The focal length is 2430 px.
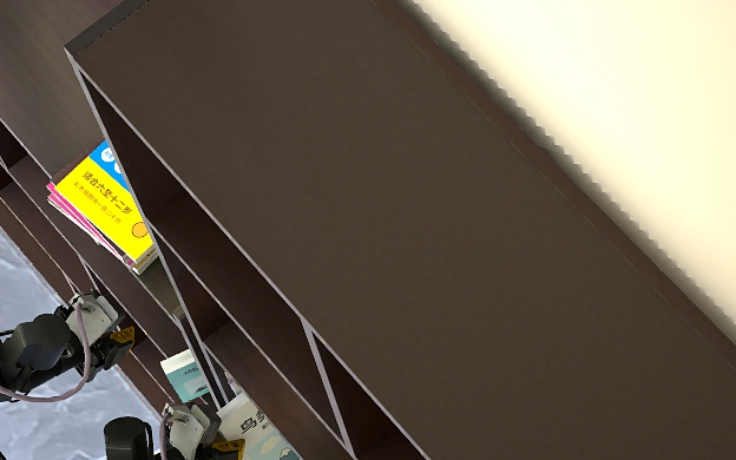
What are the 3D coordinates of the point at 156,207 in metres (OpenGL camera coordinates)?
(-0.252, 0.027, -2.879)

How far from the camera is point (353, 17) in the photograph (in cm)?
251.5

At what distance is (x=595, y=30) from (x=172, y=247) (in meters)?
0.89

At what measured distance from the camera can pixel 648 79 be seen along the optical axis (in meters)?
2.07

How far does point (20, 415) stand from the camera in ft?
15.02

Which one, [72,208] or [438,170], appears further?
[72,208]

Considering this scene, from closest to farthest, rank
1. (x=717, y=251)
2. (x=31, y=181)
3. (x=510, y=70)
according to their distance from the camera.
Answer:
(x=717, y=251) < (x=510, y=70) < (x=31, y=181)

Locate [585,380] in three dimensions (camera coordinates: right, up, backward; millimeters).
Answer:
(207, -143, -2312)

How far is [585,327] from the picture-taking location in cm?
233.5

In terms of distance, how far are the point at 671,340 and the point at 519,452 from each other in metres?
0.18

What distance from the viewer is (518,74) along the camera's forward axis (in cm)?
237.9

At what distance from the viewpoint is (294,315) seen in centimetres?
280.1

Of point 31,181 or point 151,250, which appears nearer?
point 151,250

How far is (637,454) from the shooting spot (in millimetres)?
2274

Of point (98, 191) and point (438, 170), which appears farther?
point (98, 191)

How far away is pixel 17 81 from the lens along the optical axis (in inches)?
135.10

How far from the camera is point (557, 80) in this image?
2.29 meters

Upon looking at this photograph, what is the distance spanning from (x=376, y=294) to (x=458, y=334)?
0.09 metres

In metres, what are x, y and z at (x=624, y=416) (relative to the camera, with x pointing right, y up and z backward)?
(0.242, -0.176, -2.292)

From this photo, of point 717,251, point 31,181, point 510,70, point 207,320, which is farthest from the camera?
point 31,181

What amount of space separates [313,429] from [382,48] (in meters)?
0.80

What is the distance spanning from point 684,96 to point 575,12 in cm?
14.7

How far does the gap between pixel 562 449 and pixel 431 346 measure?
0.544 ft
